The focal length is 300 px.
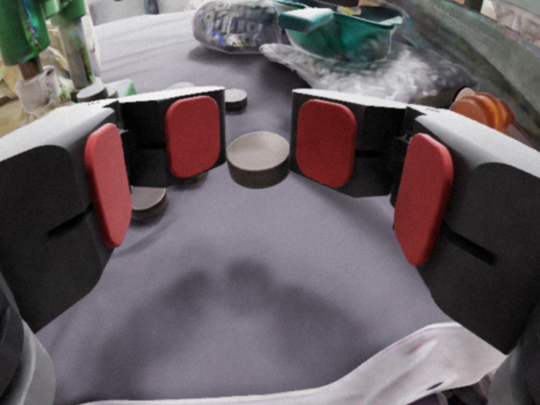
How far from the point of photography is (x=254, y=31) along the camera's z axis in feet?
1.335

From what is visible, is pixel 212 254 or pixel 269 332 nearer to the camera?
pixel 269 332

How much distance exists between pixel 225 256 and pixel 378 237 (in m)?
0.104

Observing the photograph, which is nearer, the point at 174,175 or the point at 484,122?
the point at 174,175

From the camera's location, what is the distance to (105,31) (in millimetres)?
706

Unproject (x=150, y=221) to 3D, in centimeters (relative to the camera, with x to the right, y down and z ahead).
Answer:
(-8.7, 1.3, 20.8)

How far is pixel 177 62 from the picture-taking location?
0.437 m

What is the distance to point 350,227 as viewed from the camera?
0.205 metres

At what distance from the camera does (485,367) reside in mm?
121

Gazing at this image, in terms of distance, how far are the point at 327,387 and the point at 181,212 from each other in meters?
0.154

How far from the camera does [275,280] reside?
0.177 meters

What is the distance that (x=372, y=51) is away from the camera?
32.6cm

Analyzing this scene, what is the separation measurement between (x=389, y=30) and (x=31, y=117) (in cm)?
43.3

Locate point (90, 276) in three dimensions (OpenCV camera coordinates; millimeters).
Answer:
(-48, 19, 68)

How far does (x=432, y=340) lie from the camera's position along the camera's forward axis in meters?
0.119

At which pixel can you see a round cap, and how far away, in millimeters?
(264,169), 142 millimeters

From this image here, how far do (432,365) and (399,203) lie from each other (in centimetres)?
9.8

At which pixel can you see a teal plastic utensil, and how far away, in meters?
(332, 25), 0.296 meters

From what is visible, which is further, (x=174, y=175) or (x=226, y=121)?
(x=226, y=121)
